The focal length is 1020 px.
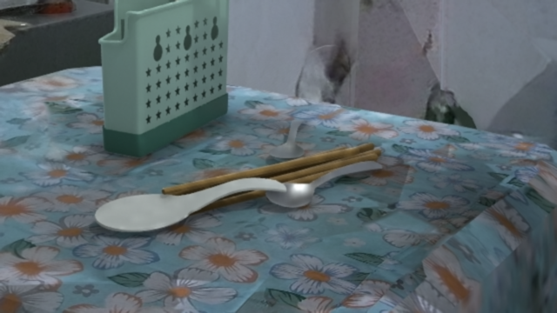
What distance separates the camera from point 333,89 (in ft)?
8.91

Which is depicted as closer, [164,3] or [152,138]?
[152,138]

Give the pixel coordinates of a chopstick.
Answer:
(279, 168)

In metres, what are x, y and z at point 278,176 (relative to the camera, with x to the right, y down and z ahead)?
(0.000, 0.019, 0.972)

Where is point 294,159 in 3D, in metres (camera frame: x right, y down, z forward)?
(0.016, 0.003, 0.990)

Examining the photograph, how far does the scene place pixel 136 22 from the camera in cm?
96.5

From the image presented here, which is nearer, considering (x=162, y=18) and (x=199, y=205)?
(x=199, y=205)

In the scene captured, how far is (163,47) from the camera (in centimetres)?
101.5

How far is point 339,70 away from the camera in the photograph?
2.73 meters

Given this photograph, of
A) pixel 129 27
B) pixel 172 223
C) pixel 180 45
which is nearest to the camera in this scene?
pixel 172 223

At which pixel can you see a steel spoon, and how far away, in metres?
[296, 198], 0.917 metres

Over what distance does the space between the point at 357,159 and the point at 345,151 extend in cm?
1.6

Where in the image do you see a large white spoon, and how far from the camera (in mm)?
(167, 209), 858 mm

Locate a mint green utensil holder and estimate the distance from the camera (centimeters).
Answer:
[178,66], 105.1 centimeters

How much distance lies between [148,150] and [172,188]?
155mm

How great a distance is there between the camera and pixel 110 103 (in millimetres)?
1005

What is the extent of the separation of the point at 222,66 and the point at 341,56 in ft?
5.35

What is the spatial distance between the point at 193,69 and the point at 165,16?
0.09m

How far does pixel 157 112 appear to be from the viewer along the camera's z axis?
3.462ft

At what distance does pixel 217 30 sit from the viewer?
3.671 ft

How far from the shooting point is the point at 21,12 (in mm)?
2084
